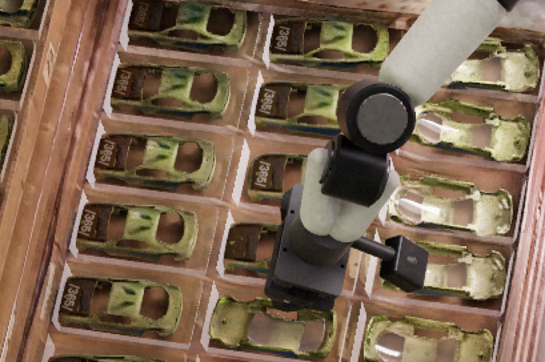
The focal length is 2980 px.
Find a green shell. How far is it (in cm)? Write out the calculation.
Position in the image: (124, 293)
Edge pixels: (61, 297), (181, 312)
Apparent size = √((181 - 61)² + (312 - 297)²) = 121 px
Real size ≈ 12.0 cm
Distance from the camera = focal length × real size / apparent size = 2980 × 12.0 / 121 = 295.5 cm
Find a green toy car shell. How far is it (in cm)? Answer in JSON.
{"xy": [247, 230], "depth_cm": 294.9}
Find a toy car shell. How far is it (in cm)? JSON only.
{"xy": [497, 220], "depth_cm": 296.7}
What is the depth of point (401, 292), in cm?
291.1
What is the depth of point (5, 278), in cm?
282.1
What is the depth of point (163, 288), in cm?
291.3
